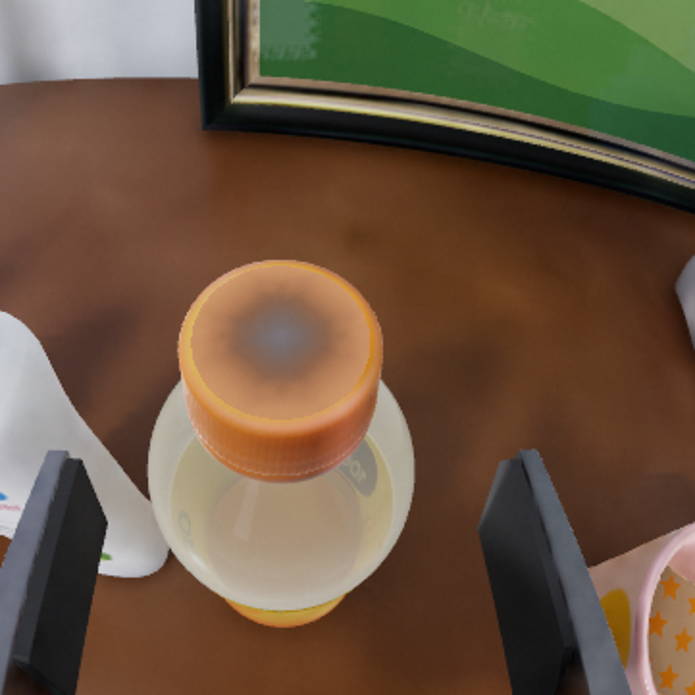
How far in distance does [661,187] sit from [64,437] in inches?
19.13

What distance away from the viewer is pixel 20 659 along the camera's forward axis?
0.063 meters

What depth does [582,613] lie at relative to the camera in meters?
0.077

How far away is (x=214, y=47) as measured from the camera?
1.183ft

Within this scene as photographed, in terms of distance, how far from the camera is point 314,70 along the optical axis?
0.391m

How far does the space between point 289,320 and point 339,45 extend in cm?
36.8

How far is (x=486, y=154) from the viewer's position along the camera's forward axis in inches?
16.61

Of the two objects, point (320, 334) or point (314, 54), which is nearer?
point (320, 334)

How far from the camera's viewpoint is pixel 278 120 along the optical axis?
1.340 ft

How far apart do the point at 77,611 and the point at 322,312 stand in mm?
69

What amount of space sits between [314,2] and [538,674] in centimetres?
40.8

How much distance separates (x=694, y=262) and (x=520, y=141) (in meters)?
0.164

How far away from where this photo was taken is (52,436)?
0.410 ft

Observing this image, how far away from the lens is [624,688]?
0.220ft

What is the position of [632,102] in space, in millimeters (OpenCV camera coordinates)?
(234, -199, 386)

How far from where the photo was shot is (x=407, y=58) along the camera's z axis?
14.99 inches

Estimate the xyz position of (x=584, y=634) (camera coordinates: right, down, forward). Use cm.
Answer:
(3.8, 4.4, 7.4)

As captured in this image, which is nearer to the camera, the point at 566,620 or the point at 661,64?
the point at 566,620

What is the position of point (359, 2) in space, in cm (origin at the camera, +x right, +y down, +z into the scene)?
(1.5, -24.6, 34.8)

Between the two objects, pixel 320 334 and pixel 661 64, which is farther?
pixel 661 64
